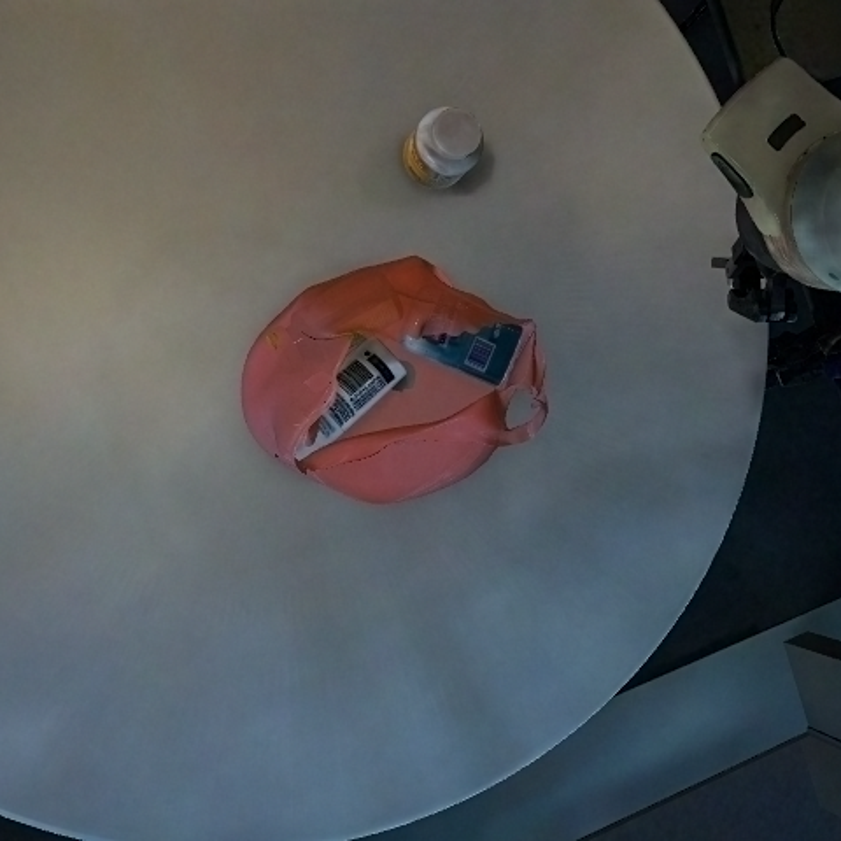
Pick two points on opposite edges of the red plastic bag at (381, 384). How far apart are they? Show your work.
Physical span: about 25.7 cm
Edge pixels: (248, 429), (536, 334)
Span in the image = sqrt((536 - 248)^2 + (429 - 334)^2) = 303 px
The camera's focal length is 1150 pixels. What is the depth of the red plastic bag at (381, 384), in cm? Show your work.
Distance from the camera = focal length * physical span / span in the image = 1150 * 25.7 / 303 = 97.5 cm
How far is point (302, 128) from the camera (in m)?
0.969
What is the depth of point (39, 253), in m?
0.902
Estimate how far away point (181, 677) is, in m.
0.933
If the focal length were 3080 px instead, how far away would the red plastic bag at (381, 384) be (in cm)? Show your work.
Distance from the camera = focal length * physical span / span in the image = 3080 * 25.7 / 303 = 261.2 cm
